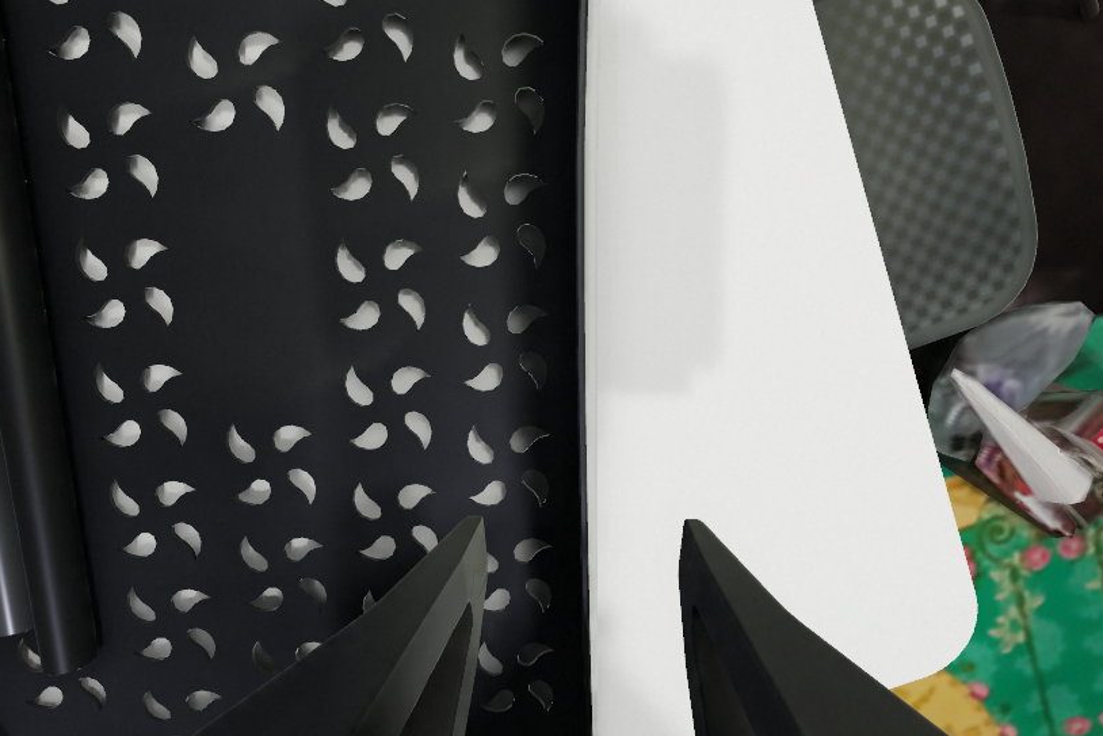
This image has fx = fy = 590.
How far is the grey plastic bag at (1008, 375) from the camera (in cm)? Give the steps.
True span ≈ 12.3 cm
Opposite edges: (966, 333), (1033, 400)
Span in pixels = √((1033 - 966)² + (400 - 333)²) = 95 px
Depth = focal length · true span / span in pixels = 590 · 12.3 / 95 = 76.4 cm
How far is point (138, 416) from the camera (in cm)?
16.7
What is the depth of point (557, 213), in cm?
15.8
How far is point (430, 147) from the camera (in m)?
0.15
